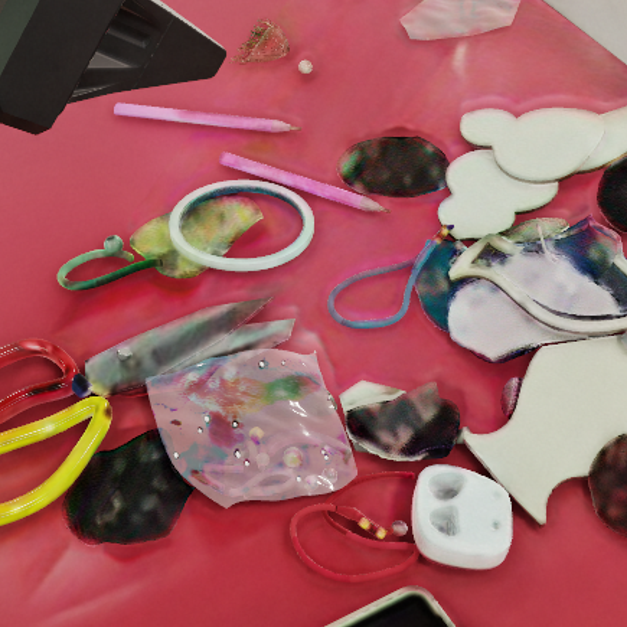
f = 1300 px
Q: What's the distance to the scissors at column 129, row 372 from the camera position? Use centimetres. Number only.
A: 73.7
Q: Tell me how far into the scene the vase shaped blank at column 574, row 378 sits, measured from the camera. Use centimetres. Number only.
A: 72.1
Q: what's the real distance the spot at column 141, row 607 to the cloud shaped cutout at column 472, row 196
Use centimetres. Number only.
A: 36.2
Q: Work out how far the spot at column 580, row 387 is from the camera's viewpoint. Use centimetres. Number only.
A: 71.6
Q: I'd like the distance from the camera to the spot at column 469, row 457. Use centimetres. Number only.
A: 69.1
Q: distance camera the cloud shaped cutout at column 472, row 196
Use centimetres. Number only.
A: 84.9
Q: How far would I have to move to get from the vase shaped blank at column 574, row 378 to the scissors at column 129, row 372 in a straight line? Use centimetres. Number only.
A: 24.9
